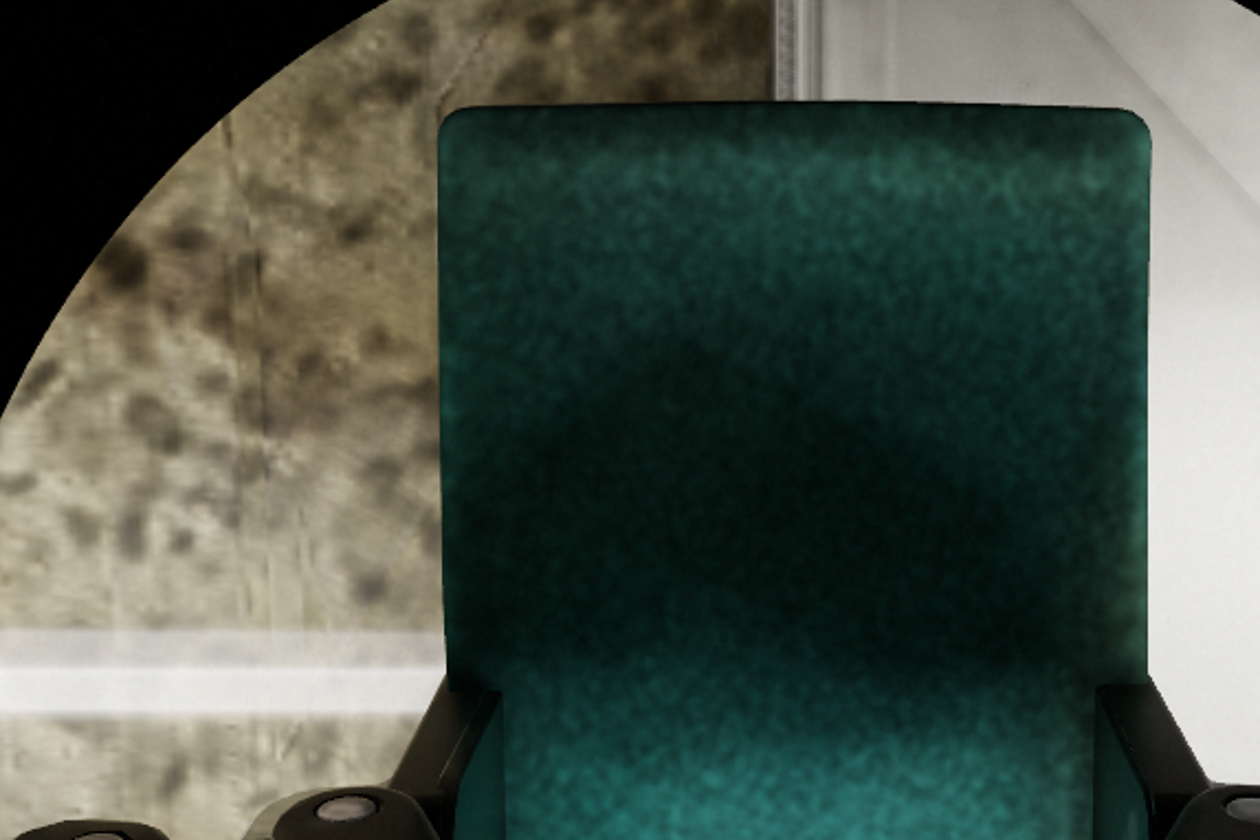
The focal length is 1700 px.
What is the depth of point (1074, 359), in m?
0.169
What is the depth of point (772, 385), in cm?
16.9
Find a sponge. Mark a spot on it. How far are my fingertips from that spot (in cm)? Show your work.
Where the fingertips would meet: at (799, 733), depth ≈ 18.9 cm
Sponge: at (849, 418), depth ≈ 16.9 cm
Forward = object depth - fingertip depth = 16.9 - 18.9 = -2.0 cm
Right of the fingertips ≈ 0.5 cm
Down from the fingertips ≈ -3.6 cm
Straight-line distance = √(forward² + right² + down²) = √((-2.0)² + 0.5² + (-3.6)²) = 4.1 cm
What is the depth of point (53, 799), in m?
0.248
